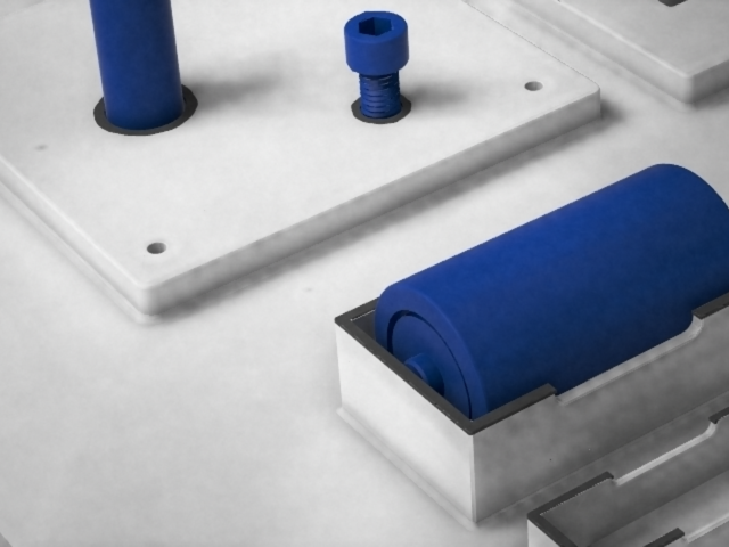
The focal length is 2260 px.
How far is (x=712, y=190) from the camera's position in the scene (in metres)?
0.388

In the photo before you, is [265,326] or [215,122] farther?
[215,122]

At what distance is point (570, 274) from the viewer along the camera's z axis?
37.3cm

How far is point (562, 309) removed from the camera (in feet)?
1.213

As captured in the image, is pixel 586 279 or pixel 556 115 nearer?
pixel 586 279

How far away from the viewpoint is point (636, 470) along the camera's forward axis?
0.365 metres

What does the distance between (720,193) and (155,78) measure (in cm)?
11.5

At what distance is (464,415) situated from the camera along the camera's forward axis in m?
0.362

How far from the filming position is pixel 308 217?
0.433 m

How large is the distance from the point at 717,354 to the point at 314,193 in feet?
0.301

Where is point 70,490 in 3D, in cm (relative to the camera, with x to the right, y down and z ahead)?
(-5.0, 3.7, 38.4)

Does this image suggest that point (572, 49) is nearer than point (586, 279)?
No

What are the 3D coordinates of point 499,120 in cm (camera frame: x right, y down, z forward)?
(2.7, -3.1, 45.6)

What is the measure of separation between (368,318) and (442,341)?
0.075ft

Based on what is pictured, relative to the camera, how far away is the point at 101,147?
45.7 centimetres

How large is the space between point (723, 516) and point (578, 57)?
0.524ft

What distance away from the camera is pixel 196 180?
1.460 ft
